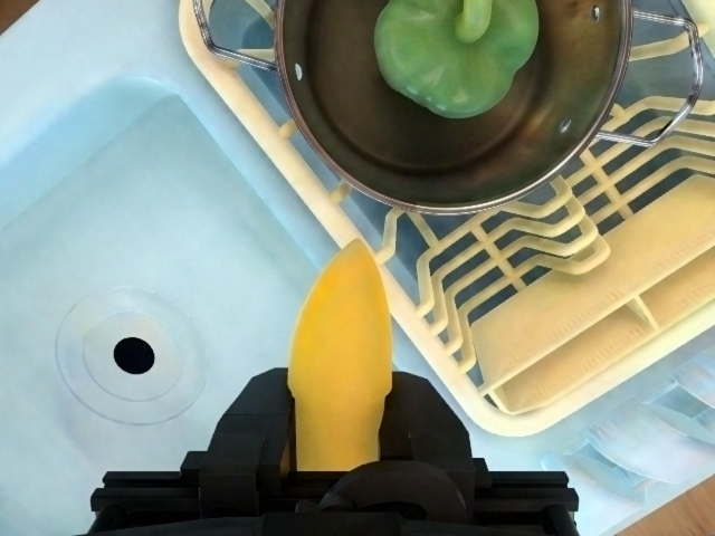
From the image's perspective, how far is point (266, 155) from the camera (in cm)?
20.5

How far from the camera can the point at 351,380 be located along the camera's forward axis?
0.155 metres

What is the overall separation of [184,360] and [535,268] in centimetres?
15.6

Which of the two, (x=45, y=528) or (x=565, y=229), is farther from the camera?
(x=45, y=528)

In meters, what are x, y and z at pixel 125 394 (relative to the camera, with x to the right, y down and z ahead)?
(-0.104, 0.057, 0.291)

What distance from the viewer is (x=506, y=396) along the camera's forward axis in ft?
0.754

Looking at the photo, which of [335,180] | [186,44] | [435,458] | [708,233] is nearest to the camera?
[435,458]

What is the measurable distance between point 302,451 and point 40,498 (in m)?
0.202

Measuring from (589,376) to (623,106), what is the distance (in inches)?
4.29

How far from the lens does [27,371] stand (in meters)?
0.285

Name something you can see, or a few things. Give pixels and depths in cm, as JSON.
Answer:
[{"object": "yellow dish rack", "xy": [585, 353], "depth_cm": 22.6}]

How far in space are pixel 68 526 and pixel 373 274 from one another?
232 millimetres

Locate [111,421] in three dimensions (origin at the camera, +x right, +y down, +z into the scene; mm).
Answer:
(-111, 69, 292)

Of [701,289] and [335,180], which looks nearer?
[701,289]

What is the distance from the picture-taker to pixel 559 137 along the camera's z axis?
19.9cm

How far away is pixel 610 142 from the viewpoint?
0.258 m

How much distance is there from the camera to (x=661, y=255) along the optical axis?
0.217 metres

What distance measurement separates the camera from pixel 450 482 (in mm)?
123
